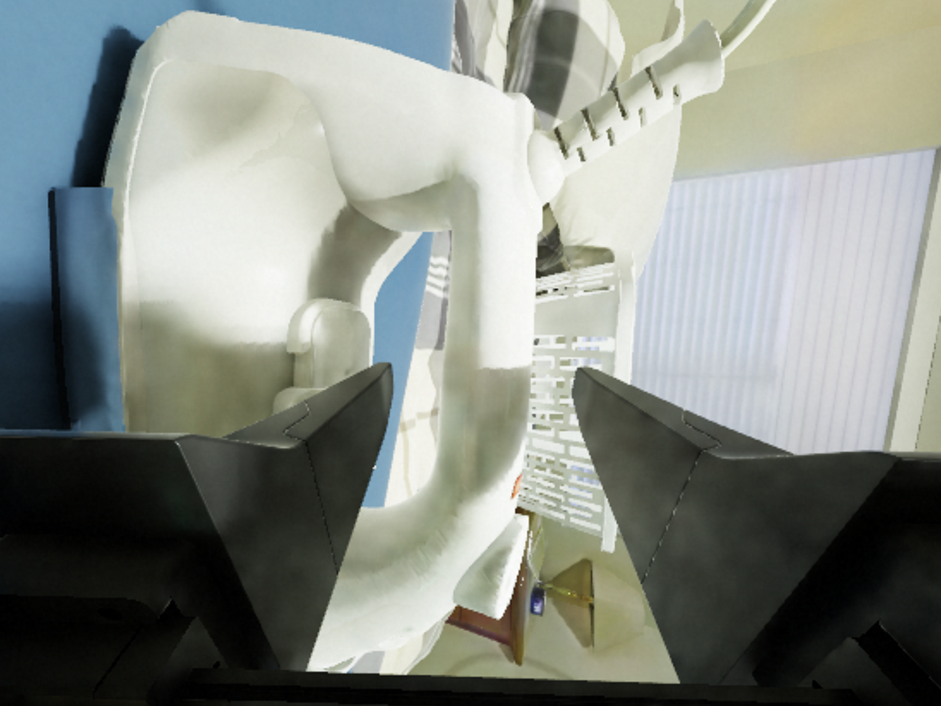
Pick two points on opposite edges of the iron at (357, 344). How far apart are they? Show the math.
Actual size ≈ 13.4 cm
Edges: (53, 331), (532, 353)
Apparent size = √((532 − 53)² + (353 − 331)²) = 480 px
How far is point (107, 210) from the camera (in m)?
0.09
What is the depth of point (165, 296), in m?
0.10
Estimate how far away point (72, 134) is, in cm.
10.1
